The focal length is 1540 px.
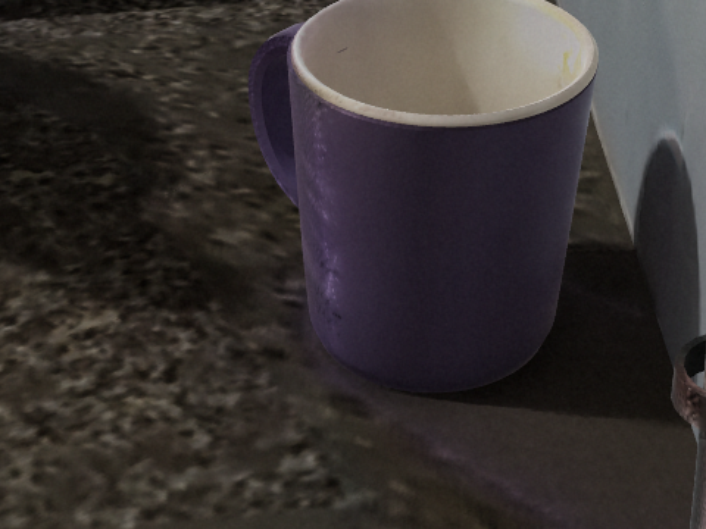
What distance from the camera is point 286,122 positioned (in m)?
0.521

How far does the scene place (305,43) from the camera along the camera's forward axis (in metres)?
0.460

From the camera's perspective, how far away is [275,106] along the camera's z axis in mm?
516

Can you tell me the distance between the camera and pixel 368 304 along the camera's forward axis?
1.514 feet

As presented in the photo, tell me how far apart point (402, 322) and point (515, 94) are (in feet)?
0.291

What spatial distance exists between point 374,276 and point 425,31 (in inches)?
3.55

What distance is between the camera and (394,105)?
506 millimetres

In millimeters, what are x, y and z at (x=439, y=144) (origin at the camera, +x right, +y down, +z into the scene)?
(23, -33, 420)

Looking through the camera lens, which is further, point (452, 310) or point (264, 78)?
point (264, 78)

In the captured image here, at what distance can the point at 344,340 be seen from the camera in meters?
0.477

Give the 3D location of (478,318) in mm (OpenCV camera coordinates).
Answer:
(38, 16, 460)

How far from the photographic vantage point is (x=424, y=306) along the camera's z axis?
1.494 feet

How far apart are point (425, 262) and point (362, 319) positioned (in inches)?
1.29

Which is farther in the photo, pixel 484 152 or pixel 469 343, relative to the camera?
pixel 469 343

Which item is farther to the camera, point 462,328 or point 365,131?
point 462,328

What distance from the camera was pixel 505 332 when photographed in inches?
18.47

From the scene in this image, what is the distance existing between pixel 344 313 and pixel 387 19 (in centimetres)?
9.6
